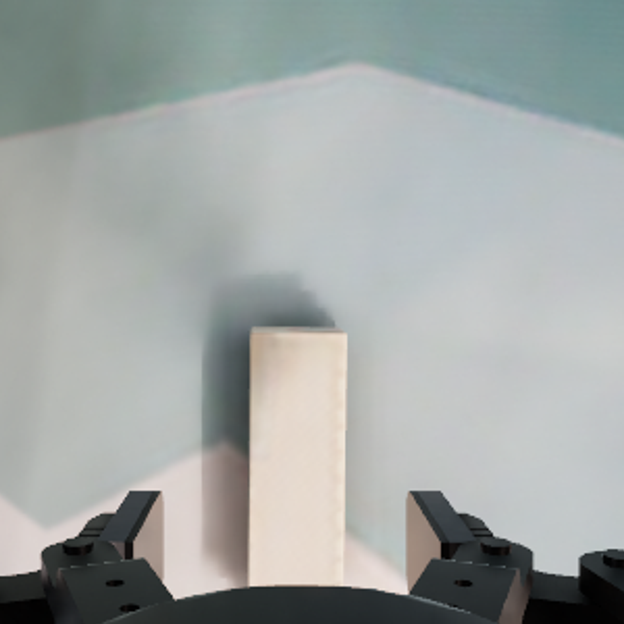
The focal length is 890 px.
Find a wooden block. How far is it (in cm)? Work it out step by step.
Pixel: (279, 404)
Edge pixels: (249, 456), (344, 457)
Size in the image = √((344 - 249)² + (457 - 456)²) = 95 px
Real size ≈ 2.4 cm
Distance from the camera = focal length · real size / size in the image = 890 · 2.4 / 95 = 22.5 cm
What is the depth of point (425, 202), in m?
0.244
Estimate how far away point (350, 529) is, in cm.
24.5
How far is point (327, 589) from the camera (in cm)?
6.3
